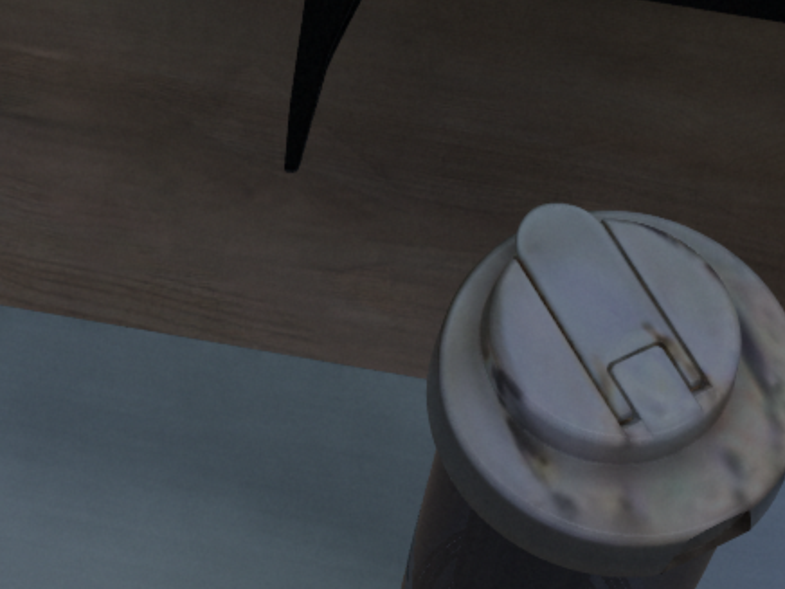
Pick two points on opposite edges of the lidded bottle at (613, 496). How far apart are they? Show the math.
Actual size: about 7.0 cm
Edges: (428, 422), (726, 542)
Size in the image = sqrt((726 - 428)^2 + (542 - 422)^2) = 321 px
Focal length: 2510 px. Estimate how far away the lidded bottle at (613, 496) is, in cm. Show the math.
Distance = focal length * actual size / size in the image = 2510 * 7.0 / 321 = 54.7 cm
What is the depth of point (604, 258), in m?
0.55
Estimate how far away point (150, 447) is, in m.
0.72
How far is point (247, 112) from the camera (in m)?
1.02
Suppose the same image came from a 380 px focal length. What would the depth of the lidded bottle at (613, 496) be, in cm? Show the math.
Distance = focal length * actual size / size in the image = 380 * 7.0 / 321 = 8.3 cm
